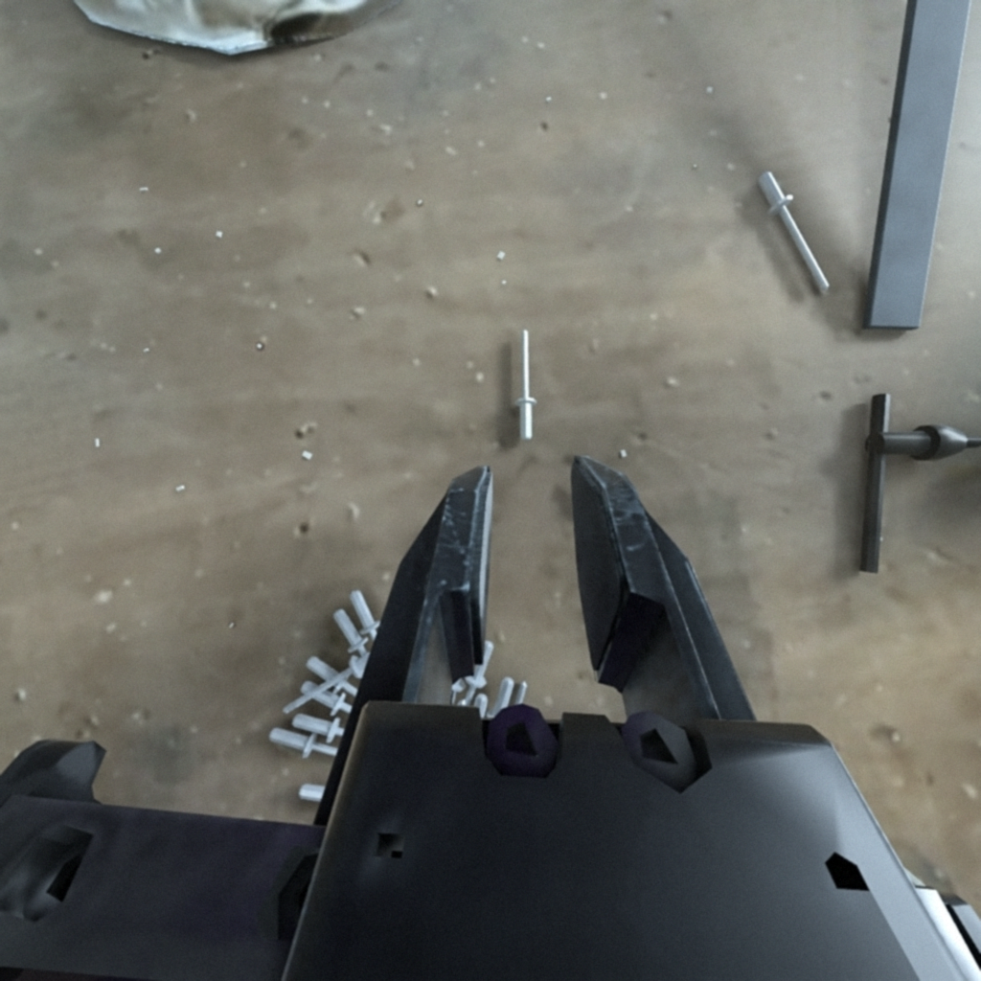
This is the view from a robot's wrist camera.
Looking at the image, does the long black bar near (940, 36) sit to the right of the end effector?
Yep
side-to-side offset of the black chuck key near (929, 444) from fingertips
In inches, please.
5.1 right
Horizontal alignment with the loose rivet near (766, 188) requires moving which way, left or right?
right
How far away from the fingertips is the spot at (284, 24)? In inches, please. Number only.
8.2
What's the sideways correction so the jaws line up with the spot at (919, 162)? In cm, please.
12.7 right
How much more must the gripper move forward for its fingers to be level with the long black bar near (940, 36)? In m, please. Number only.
0.104
